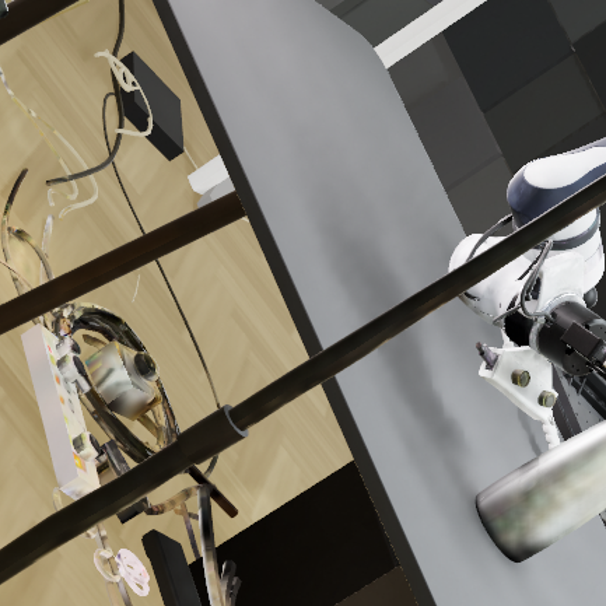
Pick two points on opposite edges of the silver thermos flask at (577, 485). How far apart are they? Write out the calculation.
Physical span: about 8.9 cm
Edges: (555, 446), (594, 516)
Span in pixels = sqrt((594 - 555)^2 + (516 - 446)^2) = 80 px
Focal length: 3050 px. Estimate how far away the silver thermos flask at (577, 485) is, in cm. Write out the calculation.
Distance from the camera = focal length * physical span / span in pixels = 3050 * 8.9 / 80 = 339.3 cm
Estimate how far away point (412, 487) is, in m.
3.294
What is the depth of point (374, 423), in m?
3.304
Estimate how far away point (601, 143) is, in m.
3.586
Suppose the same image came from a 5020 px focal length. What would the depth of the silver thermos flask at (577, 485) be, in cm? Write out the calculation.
Distance from the camera = focal length * physical span / span in pixels = 5020 * 8.9 / 80 = 558.5 cm
